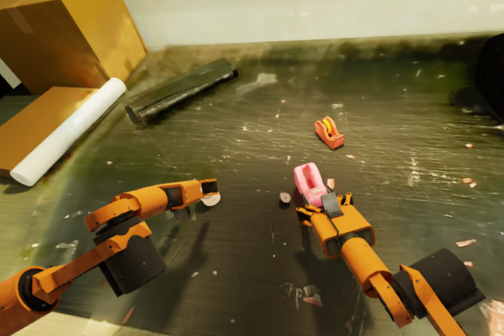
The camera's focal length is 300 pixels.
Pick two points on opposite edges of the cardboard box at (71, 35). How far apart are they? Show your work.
Actual size ≈ 52.2 cm
Edge pixels: (8, 67), (127, 8)
Size in pixels = √((127 - 8)² + (67 - 8)²) = 133 px
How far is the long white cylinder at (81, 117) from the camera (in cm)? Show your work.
Actual size ≈ 48.7 cm
Edge pixels: (18, 181), (120, 79)
Size in pixels = √((120 - 18)² + (181 - 79)²) = 144 px
Depth = focal length · actual size / size in pixels = 300 · 48.7 / 144 = 101.5 cm
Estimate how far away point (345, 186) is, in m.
0.734
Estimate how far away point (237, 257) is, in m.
0.649
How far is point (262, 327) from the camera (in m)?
0.548
